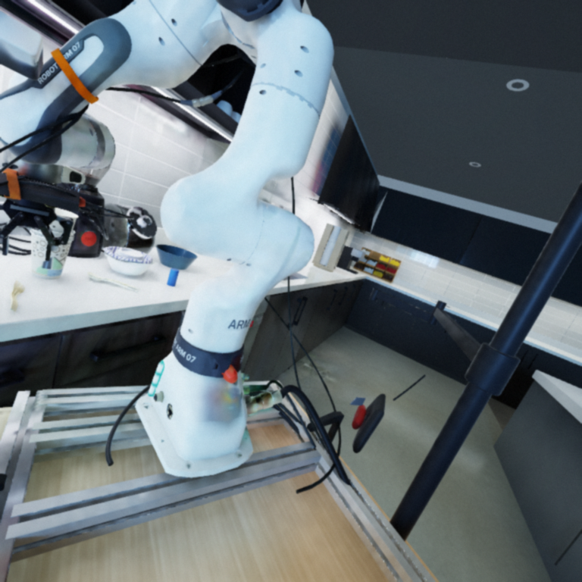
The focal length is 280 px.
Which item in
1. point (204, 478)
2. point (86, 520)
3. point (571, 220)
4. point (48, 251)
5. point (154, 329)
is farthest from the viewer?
point (154, 329)

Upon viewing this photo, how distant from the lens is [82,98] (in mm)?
420

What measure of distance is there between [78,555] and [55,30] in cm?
125.3

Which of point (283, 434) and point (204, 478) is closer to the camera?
point (204, 478)

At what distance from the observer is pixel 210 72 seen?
1343 mm

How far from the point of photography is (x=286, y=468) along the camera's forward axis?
50.0cm

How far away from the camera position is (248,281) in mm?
451

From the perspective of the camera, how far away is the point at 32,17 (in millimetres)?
778

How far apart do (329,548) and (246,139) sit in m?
0.61

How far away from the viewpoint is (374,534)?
440mm

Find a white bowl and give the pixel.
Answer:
(124, 267)

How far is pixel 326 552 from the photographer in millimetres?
420

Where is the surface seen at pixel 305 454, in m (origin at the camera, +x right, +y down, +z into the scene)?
(0.028, 0.309, 0.537)

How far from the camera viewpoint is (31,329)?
0.57 metres

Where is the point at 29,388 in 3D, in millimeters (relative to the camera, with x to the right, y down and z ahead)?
(-567, 212, 617)

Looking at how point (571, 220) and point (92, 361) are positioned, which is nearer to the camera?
point (571, 220)

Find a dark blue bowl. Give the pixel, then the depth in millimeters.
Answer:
(178,257), 1184 millimeters

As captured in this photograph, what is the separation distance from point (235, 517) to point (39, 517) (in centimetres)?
23.9

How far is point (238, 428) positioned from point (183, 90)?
40.41 inches
